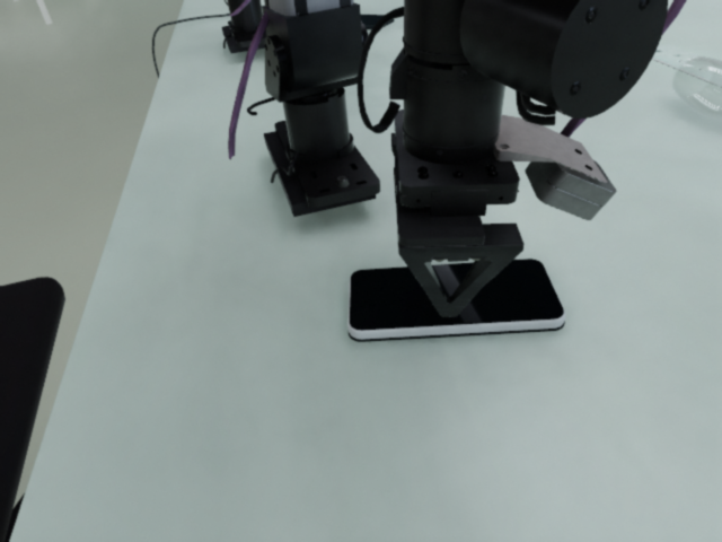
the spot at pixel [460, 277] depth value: 15.6 inches
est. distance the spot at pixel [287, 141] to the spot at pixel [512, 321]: 13.0 inches
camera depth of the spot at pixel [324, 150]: 20.2 inches
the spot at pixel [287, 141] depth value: 22.3 inches
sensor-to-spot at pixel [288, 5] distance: 16.3 inches
